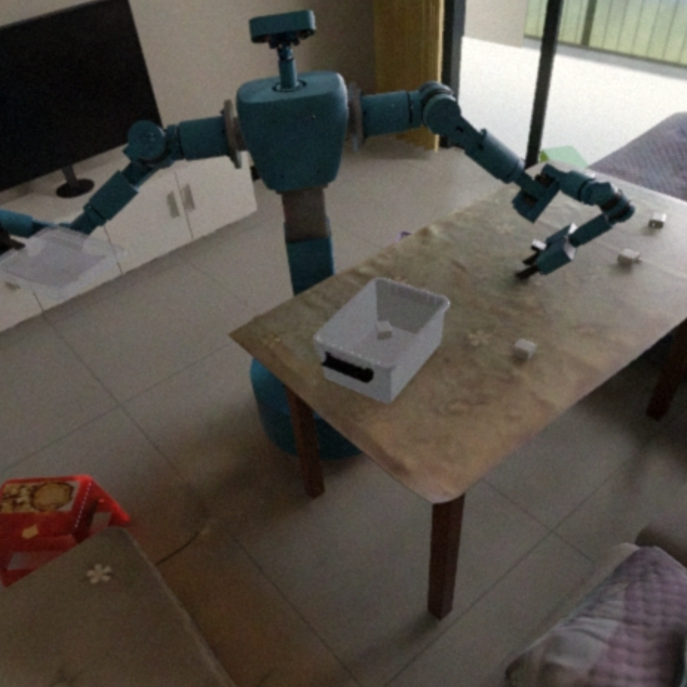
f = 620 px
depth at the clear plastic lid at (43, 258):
5.1 ft
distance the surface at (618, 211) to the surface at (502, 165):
1.1 ft
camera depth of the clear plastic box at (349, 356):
4.7 ft
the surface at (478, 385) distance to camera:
5.0 ft
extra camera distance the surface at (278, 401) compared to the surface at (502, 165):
1.4 ft
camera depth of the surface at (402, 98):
5.6 ft
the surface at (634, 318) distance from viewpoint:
5.4 ft
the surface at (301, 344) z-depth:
5.5 ft
